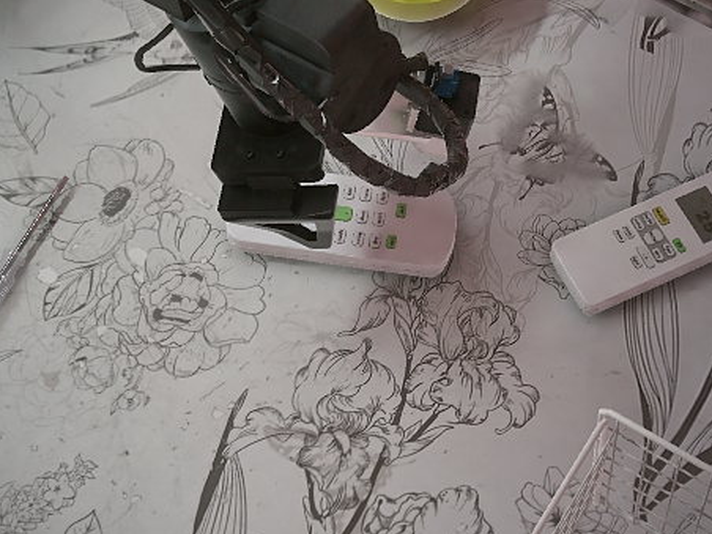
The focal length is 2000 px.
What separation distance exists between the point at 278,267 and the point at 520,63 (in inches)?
8.65

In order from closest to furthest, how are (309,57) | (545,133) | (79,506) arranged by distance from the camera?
(309,57), (79,506), (545,133)

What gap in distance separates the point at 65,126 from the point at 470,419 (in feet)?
1.08

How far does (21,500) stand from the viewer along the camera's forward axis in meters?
1.18

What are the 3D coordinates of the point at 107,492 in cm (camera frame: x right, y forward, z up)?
(-14.6, 118.2, -13.3)

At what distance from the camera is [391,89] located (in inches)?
40.94

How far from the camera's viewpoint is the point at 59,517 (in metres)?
1.17

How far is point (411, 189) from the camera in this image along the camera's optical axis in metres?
0.98

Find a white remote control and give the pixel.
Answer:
(637, 235)

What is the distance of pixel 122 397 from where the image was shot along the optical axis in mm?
1210

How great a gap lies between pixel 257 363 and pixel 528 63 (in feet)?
0.92

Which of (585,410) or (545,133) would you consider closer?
(585,410)

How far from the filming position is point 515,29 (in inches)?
52.74

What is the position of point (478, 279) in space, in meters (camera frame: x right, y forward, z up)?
(0.076, 1.251, -0.008)

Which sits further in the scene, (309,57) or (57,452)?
(57,452)

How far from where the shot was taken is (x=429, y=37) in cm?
133.6

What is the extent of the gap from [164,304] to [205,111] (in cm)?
14.3

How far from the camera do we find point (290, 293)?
124.5cm
